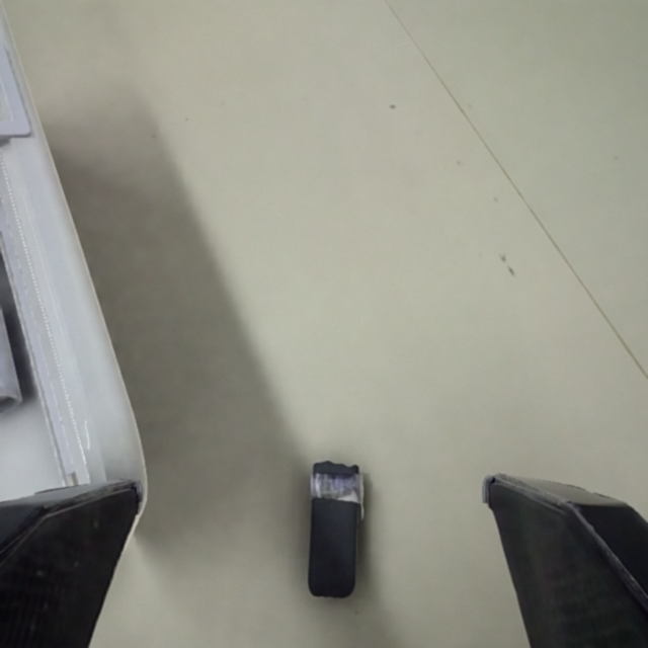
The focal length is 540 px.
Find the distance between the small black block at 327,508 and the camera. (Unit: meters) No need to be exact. approximately 0.17 m
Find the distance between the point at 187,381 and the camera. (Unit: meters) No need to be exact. approximately 0.20 m
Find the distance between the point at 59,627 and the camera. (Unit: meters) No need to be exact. approximately 0.06 m
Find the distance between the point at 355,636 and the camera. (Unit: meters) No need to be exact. approximately 0.17 m
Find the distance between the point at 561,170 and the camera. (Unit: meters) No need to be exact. approximately 0.23 m
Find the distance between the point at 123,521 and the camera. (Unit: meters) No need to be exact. approximately 0.08 m
